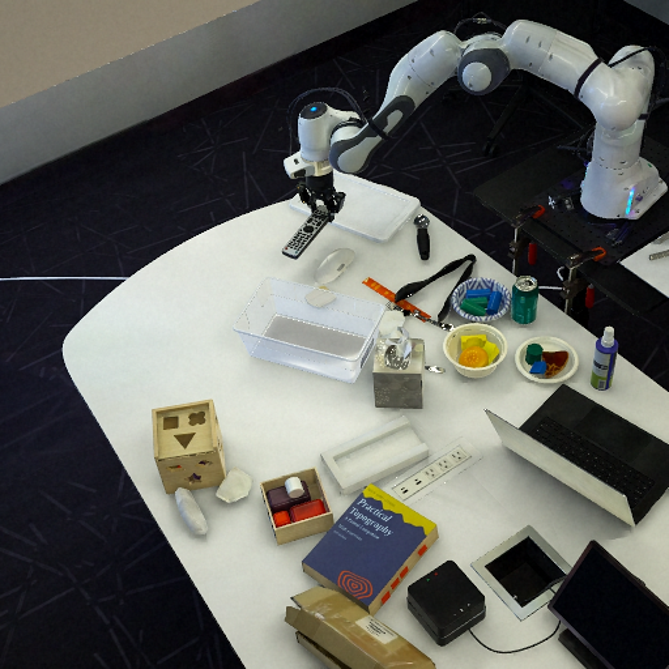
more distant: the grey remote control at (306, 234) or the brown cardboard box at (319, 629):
grey remote control
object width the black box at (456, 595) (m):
0.13
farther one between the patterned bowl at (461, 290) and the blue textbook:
patterned bowl
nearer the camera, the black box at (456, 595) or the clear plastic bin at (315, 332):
black box
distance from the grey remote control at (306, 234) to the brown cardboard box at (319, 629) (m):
1.15
